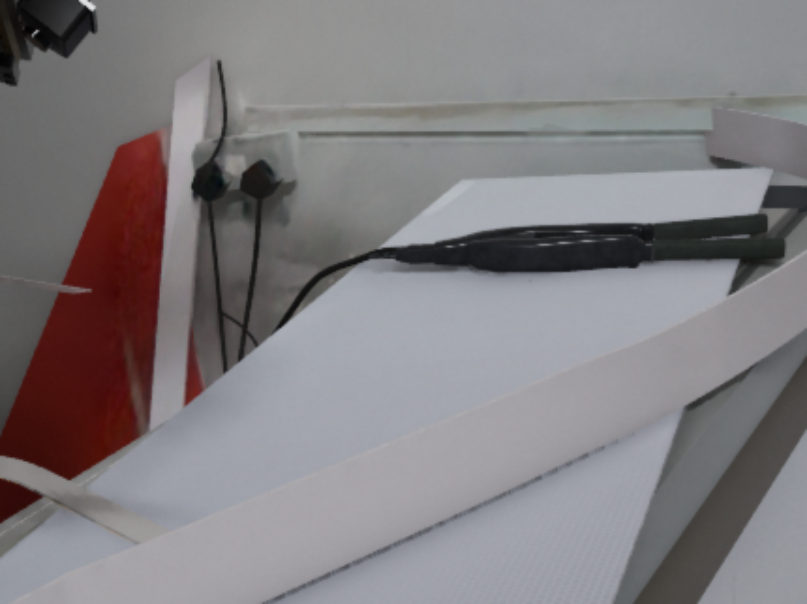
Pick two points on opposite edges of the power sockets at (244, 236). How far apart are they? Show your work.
Real size ~ 27.3 cm
Endpoints: (244, 133), (244, 345)
Apparent size = 345 - 133 = 212 px
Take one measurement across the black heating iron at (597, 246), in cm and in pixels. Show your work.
Real size ~ 29.3 cm
Endpoints: (367, 258), (753, 238)
Apparent size = sqrt((753 - 367)**2 + (258 - 238)**2) = 387 px
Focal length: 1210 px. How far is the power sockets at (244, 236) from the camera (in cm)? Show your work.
Distance from the camera = focal length * real size / apparent size = 1210 * 27.3 / 212 = 155.8 cm
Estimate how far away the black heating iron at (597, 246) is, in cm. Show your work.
Distance from the camera = focal length * real size / apparent size = 1210 * 29.3 / 387 = 91.6 cm
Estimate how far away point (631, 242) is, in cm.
91.9
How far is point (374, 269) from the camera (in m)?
1.020
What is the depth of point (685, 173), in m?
1.177
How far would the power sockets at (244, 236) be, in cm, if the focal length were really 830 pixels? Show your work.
Distance from the camera = focal length * real size / apparent size = 830 * 27.3 / 212 = 106.9 cm
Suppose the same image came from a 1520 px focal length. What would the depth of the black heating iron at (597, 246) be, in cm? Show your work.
Distance from the camera = focal length * real size / apparent size = 1520 * 29.3 / 387 = 115.1 cm
